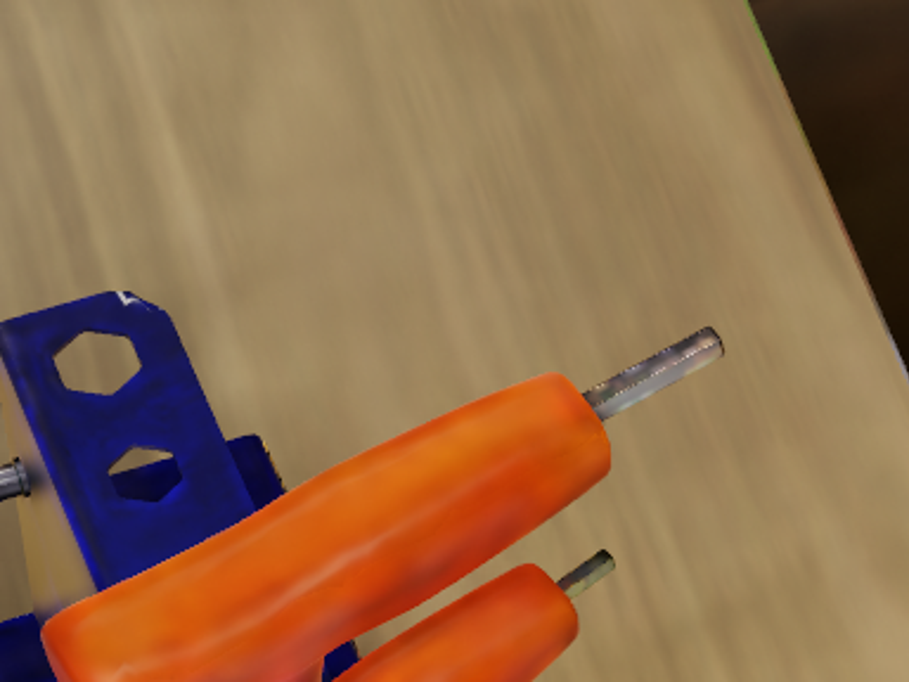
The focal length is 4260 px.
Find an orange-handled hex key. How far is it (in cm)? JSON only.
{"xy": [211, 621], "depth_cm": 50.9}
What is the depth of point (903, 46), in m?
1.226
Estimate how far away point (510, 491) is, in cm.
52.1
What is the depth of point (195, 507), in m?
0.607
